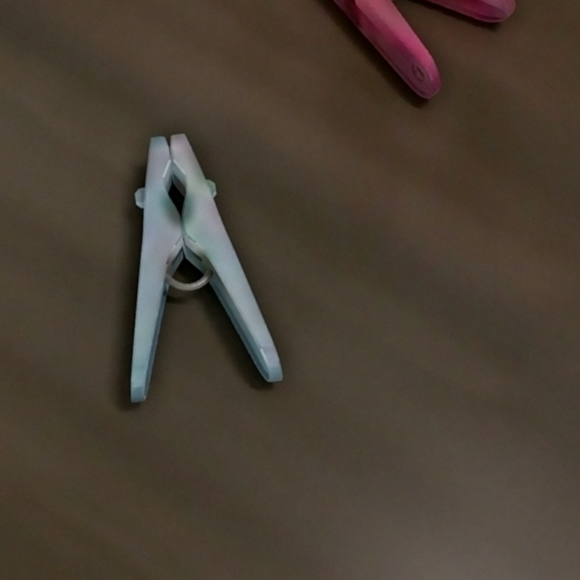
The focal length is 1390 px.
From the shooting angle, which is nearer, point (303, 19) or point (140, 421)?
point (140, 421)

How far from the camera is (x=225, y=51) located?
31.6 cm

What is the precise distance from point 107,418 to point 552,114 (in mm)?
122

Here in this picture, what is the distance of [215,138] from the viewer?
30.7cm

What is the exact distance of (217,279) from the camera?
287 millimetres

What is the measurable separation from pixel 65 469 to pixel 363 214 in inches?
3.31

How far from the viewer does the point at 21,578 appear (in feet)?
0.88

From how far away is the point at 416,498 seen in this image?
10.98 inches

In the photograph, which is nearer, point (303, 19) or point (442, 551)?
point (442, 551)

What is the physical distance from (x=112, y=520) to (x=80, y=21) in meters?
0.12

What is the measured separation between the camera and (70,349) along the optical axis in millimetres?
286

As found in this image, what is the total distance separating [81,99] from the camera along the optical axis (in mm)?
309

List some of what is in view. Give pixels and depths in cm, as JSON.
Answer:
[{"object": "white clothespin", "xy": [216, 262], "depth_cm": 28.1}]

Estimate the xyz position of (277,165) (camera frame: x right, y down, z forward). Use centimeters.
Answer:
(-0.3, -2.7, 30.6)

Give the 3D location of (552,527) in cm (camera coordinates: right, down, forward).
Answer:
(5.3, 4.8, 27.9)

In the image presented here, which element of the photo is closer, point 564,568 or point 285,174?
point 564,568

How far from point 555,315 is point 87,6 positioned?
4.98 inches

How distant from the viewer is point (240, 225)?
29.9cm
